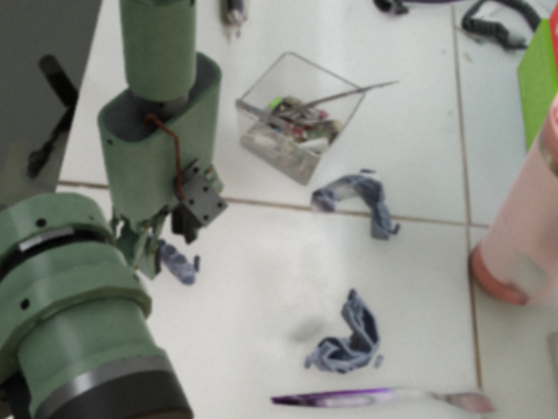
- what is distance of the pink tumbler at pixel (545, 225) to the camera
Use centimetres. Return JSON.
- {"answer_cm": 66.8}
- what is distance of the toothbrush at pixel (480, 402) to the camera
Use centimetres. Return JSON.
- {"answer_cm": 70.1}
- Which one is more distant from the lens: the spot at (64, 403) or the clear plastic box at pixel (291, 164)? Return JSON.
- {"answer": "clear plastic box at pixel (291, 164)"}
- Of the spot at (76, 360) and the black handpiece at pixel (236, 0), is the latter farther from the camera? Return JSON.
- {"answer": true}
